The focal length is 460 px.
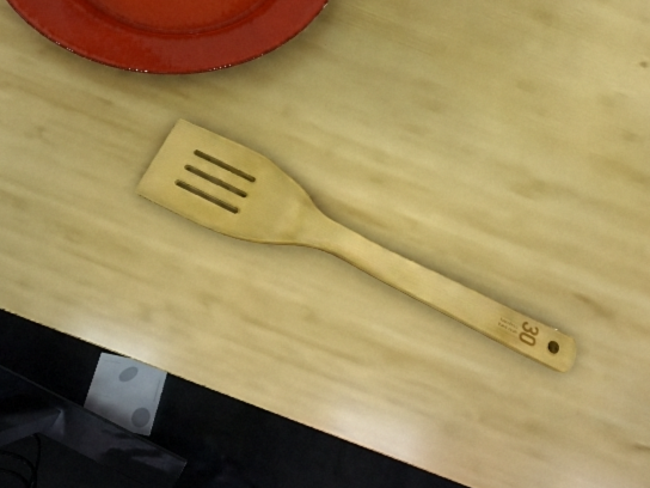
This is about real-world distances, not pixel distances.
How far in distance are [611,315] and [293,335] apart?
21.7 centimetres

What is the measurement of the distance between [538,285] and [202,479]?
35.34 inches

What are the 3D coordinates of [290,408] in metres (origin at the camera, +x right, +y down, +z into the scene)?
(-0.021, 0.095, 0.284)

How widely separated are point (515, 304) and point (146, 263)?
241 mm

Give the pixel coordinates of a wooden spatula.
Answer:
(261, 215)

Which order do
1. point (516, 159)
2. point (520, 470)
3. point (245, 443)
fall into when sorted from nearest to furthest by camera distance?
point (520, 470) → point (516, 159) → point (245, 443)

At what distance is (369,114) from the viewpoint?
0.327 m

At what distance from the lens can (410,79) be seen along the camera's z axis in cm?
33.7

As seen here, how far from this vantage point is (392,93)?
1.091 feet

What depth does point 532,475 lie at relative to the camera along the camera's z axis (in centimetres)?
29.6

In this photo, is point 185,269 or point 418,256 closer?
point 185,269

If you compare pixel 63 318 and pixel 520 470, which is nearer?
pixel 63 318

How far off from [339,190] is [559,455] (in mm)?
213

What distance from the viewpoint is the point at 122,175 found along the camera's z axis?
0.964 feet

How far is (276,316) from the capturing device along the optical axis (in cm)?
29.2

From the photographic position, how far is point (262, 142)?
311mm

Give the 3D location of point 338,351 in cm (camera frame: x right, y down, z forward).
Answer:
(0.8, 6.4, 29.3)

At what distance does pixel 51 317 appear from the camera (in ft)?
0.897
